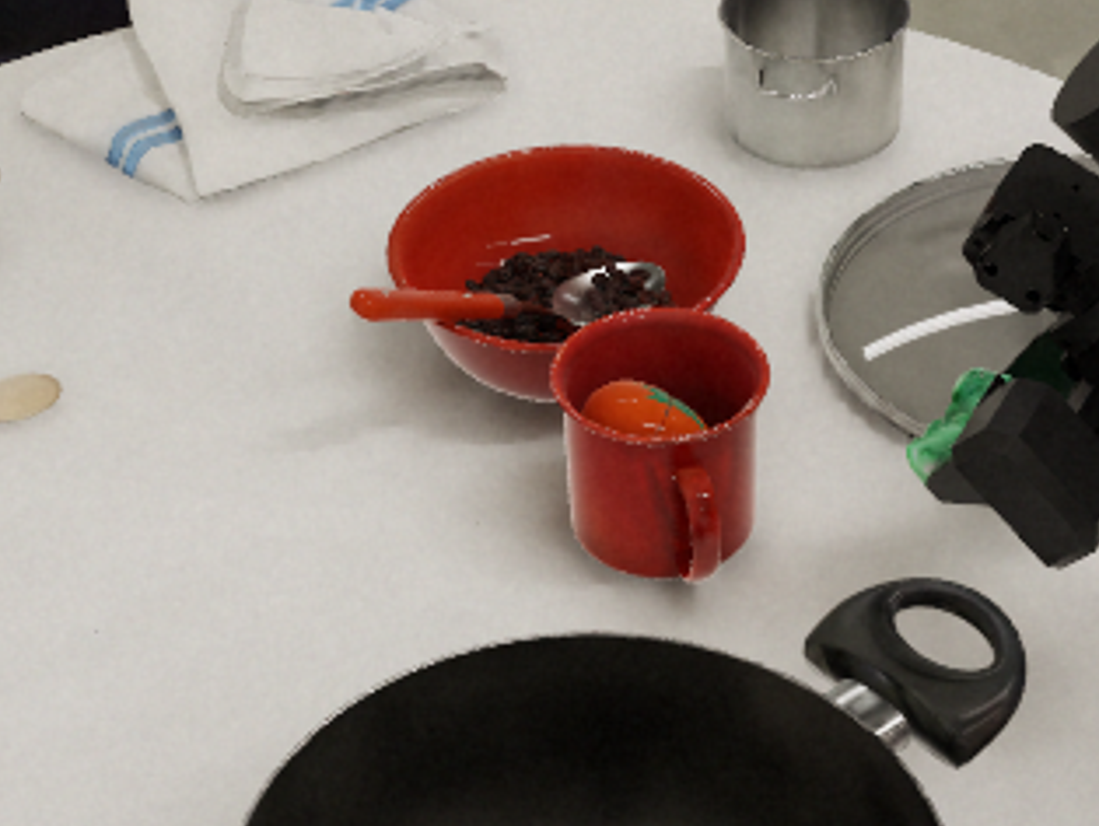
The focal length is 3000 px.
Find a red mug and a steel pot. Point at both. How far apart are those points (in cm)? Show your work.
Red mug: pixel (631, 509), depth: about 123.6 cm
Steel pot: pixel (820, 78), depth: about 146.0 cm
Offset in the image plane: about 22.8 cm
Depth offset = 146.0 - 123.6 = 22.4 cm
Total distance = sqrt(offset in the image plane^2 + depth offset^2) = sqrt(22.8^2 + 22.4^2) = 32.0 cm
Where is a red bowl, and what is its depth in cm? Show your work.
Pixel: (684, 211)
Edges: (403, 210), (744, 234)
Span in pixels = sqrt((744 - 403)^2 + (234 - 210)^2) = 342 px
Real span: about 15.8 cm
Depth = focal length * real span / span in pixels = 3000 * 15.8 / 342 = 138.6 cm
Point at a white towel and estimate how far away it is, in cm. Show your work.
Pixel: (204, 110)
Edges: (49, 130), (429, 3)
Span in pixels = sqrt((429 - 49)^2 + (130 - 3)^2) = 401 px
Real span: about 22.1 cm
Depth = focal length * real span / span in pixels = 3000 * 22.1 / 401 = 165.3 cm
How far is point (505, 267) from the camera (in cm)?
141.7
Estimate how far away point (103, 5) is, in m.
1.982
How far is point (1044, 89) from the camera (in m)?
1.543
